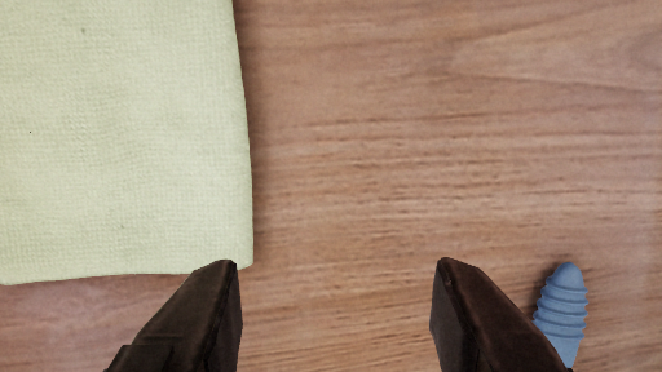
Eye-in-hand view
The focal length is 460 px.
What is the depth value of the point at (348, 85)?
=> 179 mm
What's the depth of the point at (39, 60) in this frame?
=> 162 mm
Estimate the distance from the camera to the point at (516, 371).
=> 88 mm
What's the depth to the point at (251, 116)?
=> 181 mm
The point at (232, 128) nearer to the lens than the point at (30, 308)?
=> yes
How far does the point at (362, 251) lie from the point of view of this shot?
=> 203 mm
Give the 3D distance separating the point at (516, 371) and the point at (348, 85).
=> 121 mm
